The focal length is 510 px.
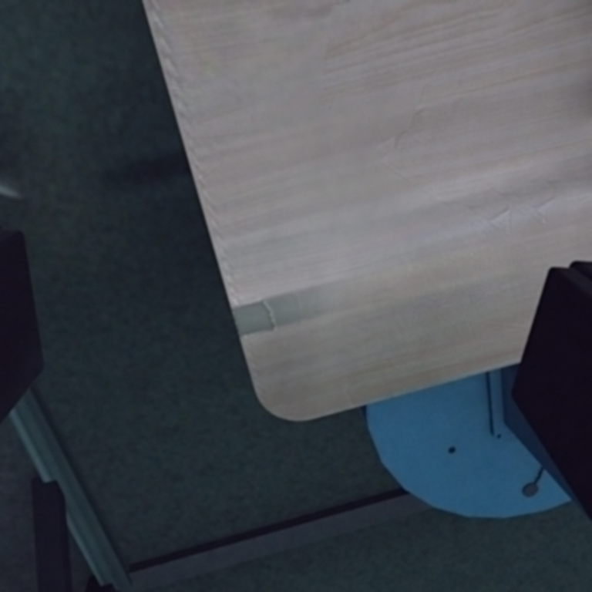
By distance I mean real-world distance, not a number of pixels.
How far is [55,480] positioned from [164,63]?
976 mm

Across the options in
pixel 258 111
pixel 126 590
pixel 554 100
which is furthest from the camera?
pixel 126 590

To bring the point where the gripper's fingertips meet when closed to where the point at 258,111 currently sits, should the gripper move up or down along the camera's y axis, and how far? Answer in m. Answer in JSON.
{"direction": "up", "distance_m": 0.106}

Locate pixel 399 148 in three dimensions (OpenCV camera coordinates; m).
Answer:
(0.062, -0.088, 0.303)

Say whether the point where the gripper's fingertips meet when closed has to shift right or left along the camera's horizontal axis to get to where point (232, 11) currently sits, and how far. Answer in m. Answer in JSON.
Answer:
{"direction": "left", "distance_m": 0.032}

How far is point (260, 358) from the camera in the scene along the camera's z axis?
1.116 feet

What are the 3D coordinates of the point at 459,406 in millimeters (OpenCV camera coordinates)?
(250, 170, 782)

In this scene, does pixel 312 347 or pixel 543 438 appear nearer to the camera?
pixel 543 438

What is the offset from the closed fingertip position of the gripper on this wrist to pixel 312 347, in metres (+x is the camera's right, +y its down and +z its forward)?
(0.013, 0.031, 0.268)

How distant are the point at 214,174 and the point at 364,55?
106 millimetres

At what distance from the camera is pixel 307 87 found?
283 millimetres

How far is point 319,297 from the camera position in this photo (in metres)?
0.330

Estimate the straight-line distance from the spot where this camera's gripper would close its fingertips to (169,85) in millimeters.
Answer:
239

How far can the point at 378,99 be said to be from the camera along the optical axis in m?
0.291

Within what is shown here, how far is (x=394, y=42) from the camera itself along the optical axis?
0.281m

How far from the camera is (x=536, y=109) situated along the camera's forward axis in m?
0.306

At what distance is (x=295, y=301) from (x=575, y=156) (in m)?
0.198

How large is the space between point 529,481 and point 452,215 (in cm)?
71.2

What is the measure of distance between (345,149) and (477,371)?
18.8 centimetres

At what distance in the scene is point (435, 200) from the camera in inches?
12.50

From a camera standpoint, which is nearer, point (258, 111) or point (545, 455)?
point (258, 111)

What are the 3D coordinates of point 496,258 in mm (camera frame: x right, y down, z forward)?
(133, -25, 338)

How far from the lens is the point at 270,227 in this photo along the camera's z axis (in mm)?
309

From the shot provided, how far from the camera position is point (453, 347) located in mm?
358

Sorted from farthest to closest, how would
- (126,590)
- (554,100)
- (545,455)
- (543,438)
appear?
1. (126,590)
2. (545,455)
3. (554,100)
4. (543,438)

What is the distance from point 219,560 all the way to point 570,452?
1258mm

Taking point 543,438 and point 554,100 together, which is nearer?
point 543,438
